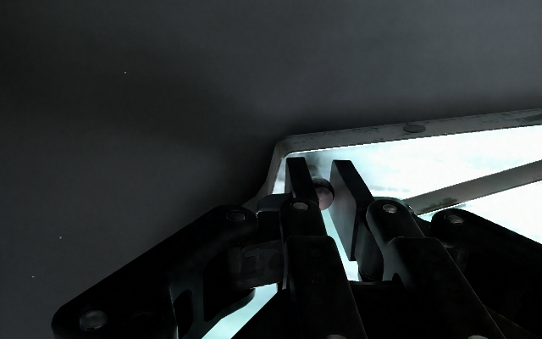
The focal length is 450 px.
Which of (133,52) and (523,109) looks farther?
(523,109)

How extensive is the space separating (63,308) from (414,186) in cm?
14.8

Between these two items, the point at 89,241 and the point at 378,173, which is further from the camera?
the point at 89,241

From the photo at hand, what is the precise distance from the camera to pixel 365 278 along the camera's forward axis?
137 millimetres

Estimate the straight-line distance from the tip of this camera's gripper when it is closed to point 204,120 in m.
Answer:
0.06

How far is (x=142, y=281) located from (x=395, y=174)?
0.13 m

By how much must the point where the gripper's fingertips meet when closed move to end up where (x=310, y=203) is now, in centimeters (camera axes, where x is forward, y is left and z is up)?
(-4.5, 0.6, -0.5)

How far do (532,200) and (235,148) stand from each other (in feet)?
0.44

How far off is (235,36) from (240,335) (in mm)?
133

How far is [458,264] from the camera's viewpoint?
128mm

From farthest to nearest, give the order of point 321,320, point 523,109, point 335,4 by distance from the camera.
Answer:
point 523,109, point 335,4, point 321,320

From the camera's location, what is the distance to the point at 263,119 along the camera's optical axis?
0.20 meters

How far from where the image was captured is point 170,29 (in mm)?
185

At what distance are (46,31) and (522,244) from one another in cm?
18.4

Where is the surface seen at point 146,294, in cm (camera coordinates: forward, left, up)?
(9.2, 2.5, -2.5)

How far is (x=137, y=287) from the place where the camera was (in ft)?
0.31

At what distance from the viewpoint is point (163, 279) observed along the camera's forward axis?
97 mm

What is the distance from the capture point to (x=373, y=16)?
18.8 centimetres

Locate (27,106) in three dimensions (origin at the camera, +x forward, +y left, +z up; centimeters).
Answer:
(19.3, 10.3, 2.7)

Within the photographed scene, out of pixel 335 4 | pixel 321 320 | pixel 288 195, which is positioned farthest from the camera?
pixel 335 4

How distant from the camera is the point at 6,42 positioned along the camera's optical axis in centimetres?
18.3

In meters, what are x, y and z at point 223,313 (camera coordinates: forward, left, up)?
(0.122, 0.013, -0.039)

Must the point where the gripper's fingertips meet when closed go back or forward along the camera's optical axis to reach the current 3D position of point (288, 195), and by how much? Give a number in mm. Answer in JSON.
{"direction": "back", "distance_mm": 29}

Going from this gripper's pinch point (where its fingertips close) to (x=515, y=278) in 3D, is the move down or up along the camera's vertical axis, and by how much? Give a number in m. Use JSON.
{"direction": "down", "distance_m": 0.022}

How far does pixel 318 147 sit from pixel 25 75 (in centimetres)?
12.4

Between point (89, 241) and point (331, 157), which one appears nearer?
point (331, 157)

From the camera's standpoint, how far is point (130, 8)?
0.593 feet
